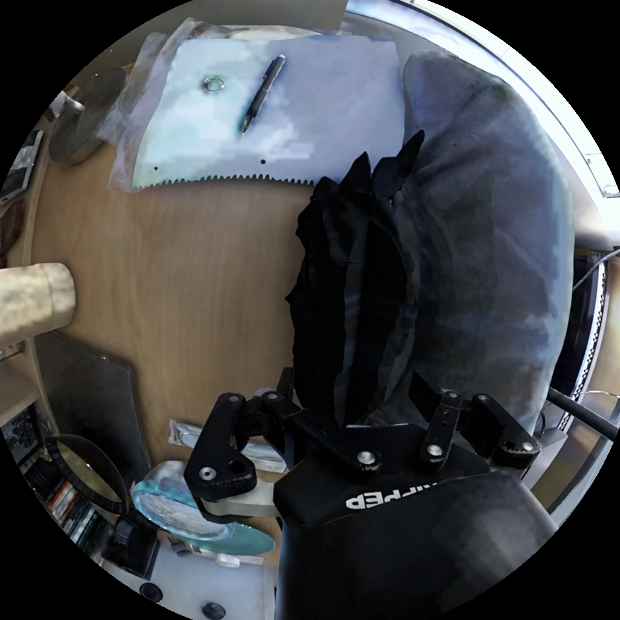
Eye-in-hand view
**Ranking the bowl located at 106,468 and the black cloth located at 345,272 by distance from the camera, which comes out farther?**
bowl

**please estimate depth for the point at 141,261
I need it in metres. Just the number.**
0.206

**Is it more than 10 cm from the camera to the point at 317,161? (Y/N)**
Y

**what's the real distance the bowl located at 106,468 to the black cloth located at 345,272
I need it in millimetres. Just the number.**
446

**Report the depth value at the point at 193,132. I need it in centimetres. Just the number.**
16.3

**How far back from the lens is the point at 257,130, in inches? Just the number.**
7.0

